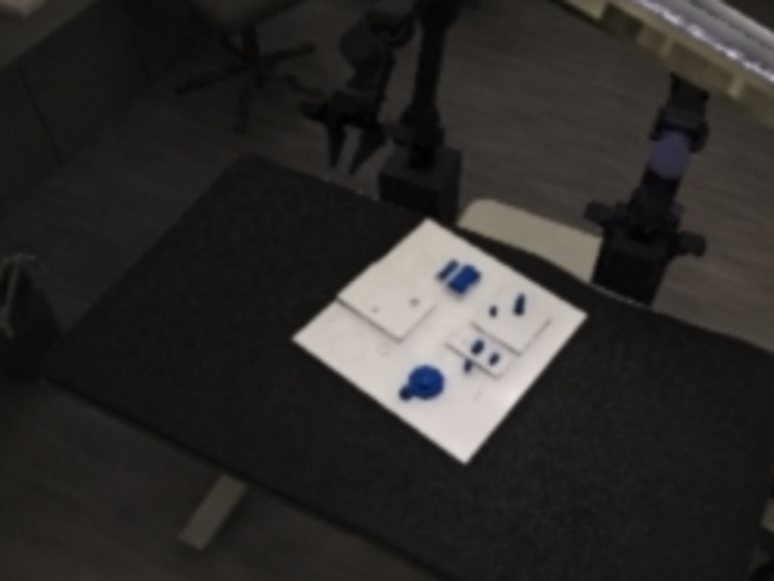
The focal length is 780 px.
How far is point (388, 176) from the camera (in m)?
1.689
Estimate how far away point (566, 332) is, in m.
1.445
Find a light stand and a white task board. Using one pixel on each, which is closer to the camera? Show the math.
Light stand: at (738, 39), depth ≈ 79.1 cm
White task board: at (363, 335), depth ≈ 140.4 cm
Comparison: 79.1 < 140.4
Closer to the camera: light stand
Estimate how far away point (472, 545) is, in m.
1.183
